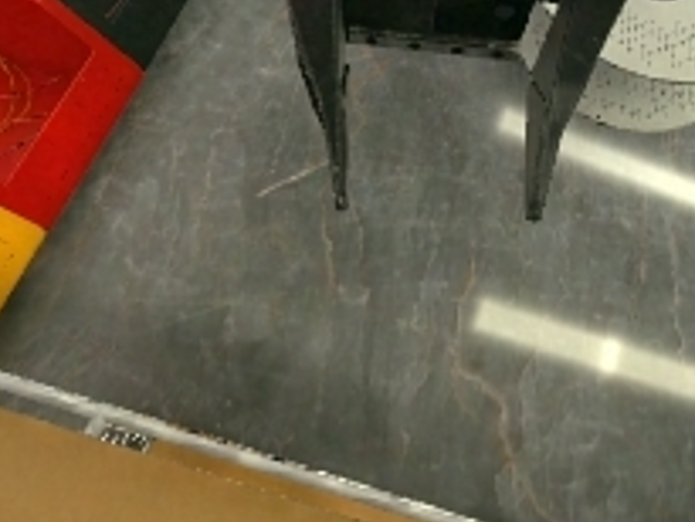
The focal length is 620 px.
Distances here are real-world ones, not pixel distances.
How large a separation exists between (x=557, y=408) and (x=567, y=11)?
0.819 feet

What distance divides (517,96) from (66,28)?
0.963ft

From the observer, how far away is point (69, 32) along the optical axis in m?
0.424

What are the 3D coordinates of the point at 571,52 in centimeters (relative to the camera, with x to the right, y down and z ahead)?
(9.0, -8.3, 23.2)

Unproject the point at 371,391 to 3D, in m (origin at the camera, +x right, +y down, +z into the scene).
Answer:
(0.020, 0.080, 0.391)

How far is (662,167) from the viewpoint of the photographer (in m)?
0.437

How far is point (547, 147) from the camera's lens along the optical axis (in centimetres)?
25.4

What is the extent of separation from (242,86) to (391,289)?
0.611 ft

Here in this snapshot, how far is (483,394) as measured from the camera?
0.384 metres

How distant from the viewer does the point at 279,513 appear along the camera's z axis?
0.441ft

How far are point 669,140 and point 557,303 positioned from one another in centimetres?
17.3

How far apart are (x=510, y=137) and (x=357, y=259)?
0.149 m

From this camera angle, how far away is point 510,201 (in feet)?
1.420

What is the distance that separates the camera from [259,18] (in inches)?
19.67

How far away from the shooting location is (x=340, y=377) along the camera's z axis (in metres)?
0.395

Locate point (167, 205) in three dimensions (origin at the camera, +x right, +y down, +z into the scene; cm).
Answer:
(-10.6, -3.6, 44.4)

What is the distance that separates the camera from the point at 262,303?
0.416 meters
